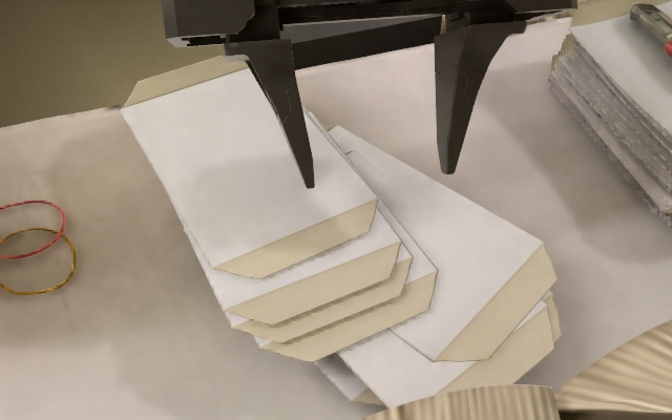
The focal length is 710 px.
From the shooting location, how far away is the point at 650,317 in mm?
402

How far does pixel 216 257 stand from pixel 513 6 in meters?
0.191

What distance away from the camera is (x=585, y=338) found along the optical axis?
393mm

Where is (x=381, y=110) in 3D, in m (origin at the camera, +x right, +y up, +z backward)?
(0.034, 0.075, -0.531)

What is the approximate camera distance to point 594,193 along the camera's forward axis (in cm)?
47.1

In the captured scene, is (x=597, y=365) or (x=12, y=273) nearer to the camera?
(x=597, y=365)

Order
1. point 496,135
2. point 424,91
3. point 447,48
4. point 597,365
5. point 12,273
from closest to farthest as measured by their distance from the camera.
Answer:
1. point 597,365
2. point 447,48
3. point 12,273
4. point 496,135
5. point 424,91

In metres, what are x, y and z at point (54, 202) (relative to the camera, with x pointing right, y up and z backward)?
(-0.185, 0.005, -0.464)

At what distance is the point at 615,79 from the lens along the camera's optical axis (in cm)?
47.6

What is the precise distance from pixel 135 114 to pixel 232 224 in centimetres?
12.0

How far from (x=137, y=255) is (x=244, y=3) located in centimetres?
19.5

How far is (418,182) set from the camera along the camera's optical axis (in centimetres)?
42.4

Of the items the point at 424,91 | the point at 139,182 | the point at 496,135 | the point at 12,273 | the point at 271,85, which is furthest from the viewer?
the point at 424,91

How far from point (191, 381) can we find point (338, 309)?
0.294 feet

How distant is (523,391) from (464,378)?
0.620ft

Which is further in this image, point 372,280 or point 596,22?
point 596,22

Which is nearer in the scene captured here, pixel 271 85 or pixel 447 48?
pixel 271 85

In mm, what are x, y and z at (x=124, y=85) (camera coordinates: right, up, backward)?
(-626, 368, -2094)

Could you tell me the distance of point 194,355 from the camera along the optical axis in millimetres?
384

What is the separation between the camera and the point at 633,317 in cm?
40.2

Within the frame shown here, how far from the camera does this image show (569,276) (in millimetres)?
423

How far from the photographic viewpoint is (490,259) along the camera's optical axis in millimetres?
381

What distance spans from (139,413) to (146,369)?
0.084ft
